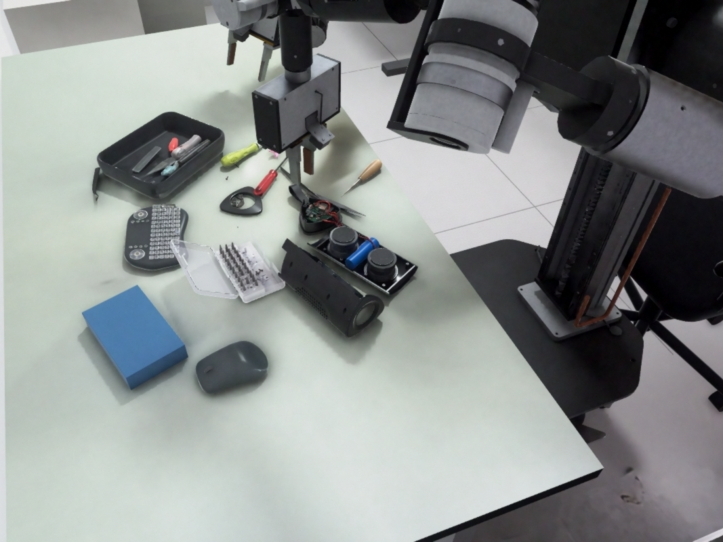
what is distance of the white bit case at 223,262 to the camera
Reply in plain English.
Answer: The white bit case at 223,262 appears at a camera distance of 94.1 cm.
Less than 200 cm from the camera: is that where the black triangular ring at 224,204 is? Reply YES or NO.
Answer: YES
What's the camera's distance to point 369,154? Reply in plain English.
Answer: Point 369,154 appears at a camera distance of 117.1 cm.
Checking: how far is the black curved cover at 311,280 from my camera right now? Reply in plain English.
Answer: The depth at the black curved cover at 311,280 is 86.9 cm.
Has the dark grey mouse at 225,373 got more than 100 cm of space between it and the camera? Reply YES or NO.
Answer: NO
